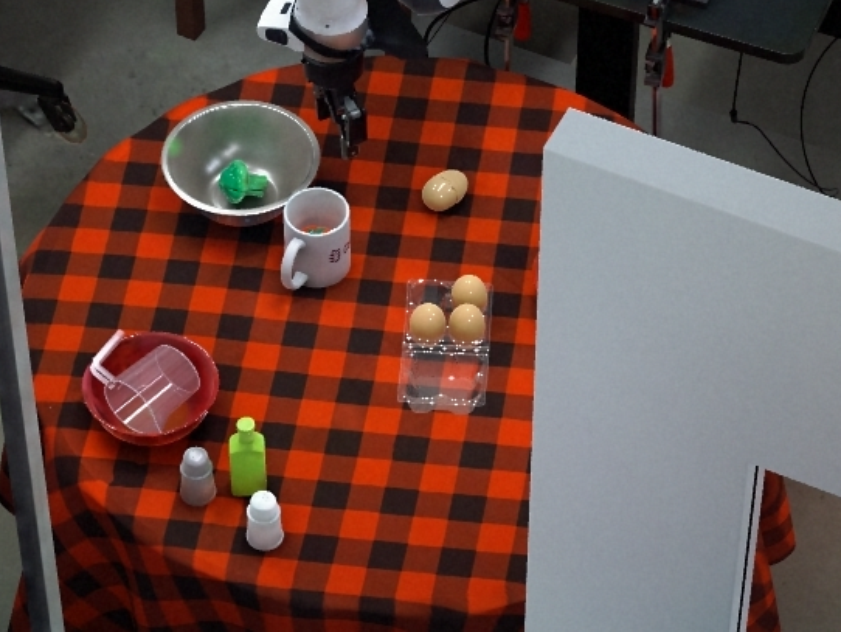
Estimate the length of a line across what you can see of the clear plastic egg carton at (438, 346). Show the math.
True span ≈ 10.5 cm
Endpoints: (402, 344), (488, 350)
Apparent span = √((488 - 402)² + (350 - 344)²) = 86 px
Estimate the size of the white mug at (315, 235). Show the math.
True span ≈ 12.3 cm
Endpoints: (315, 187), (315, 286)
Apparent span = 286 - 187 = 99 px
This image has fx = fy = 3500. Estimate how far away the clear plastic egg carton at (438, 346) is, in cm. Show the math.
Distance from the camera = focal length × true span / apparent span = 3500 × 10.5 / 86 = 427.3 cm
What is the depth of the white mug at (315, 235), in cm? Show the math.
Distance from the camera = focal length × true span / apparent span = 3500 × 12.3 / 99 = 434.8 cm
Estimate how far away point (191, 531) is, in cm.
411.0
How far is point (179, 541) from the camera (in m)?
4.101
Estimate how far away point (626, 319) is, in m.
2.476
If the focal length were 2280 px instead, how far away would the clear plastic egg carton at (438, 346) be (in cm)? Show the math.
Distance from the camera = focal length × true span / apparent span = 2280 × 10.5 / 86 = 278.4 cm
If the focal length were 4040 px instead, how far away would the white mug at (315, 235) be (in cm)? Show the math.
Distance from the camera = focal length × true span / apparent span = 4040 × 12.3 / 99 = 501.9 cm
